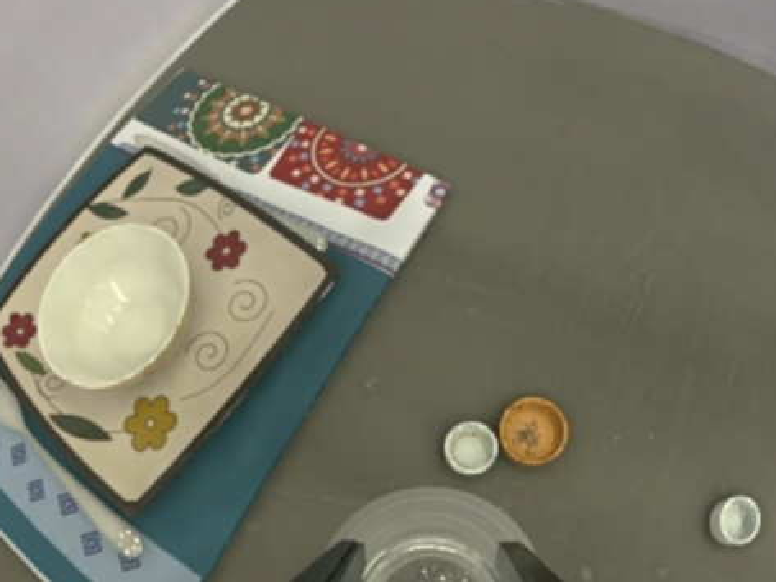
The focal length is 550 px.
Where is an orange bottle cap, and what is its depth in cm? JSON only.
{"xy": [530, 441], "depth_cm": 31.9}
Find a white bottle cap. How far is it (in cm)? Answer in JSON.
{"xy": [476, 453], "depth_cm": 31.5}
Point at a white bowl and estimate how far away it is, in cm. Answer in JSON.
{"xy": [138, 305], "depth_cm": 33.6}
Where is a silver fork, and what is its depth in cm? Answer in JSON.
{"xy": [5, 409], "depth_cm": 30.8}
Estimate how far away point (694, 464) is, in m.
0.313
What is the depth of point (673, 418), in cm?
32.7
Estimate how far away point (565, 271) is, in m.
0.375
